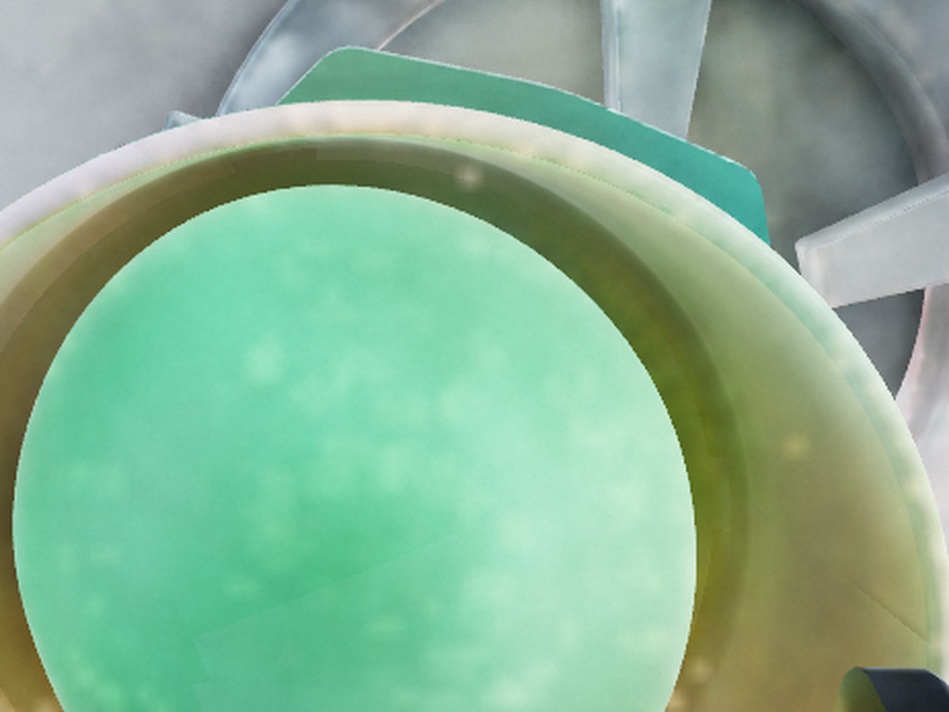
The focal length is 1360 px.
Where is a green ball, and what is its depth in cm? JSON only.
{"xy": [413, 600], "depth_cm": 9.3}
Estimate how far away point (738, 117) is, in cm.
20.4
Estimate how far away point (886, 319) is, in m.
0.214
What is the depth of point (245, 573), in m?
0.095
